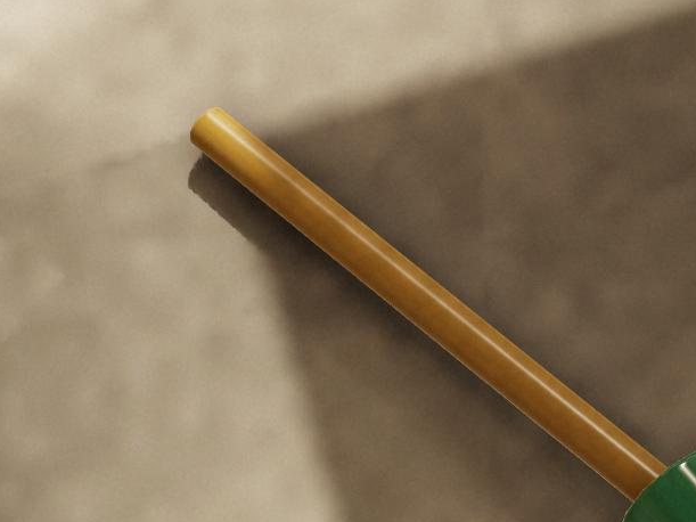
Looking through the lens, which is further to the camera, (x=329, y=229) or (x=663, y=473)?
(x=329, y=229)

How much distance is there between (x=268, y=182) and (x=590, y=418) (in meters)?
0.07

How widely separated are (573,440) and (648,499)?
0.02 metres

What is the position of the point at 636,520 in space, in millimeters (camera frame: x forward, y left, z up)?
(552, -41, -37)

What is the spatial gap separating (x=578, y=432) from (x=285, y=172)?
0.06 meters

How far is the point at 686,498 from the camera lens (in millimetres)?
548

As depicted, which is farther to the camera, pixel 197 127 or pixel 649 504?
pixel 197 127

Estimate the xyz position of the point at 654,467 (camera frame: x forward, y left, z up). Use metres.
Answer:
(0.561, -0.044, -0.030)

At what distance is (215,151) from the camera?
59.8 centimetres

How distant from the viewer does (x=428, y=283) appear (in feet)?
1.91

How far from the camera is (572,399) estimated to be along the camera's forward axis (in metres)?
0.57

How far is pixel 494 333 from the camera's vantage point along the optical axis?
1.889ft

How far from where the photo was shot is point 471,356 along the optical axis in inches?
22.63

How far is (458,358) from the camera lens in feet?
1.89

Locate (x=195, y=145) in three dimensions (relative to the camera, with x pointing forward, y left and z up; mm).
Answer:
(602, 24, 18)

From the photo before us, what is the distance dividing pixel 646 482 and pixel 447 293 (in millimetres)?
44

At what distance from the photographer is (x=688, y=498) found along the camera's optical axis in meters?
0.55

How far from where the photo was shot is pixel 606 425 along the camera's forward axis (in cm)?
56.5

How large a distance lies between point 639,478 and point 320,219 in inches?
2.60

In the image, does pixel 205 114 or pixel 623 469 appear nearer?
pixel 623 469

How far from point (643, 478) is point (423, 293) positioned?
0.149ft
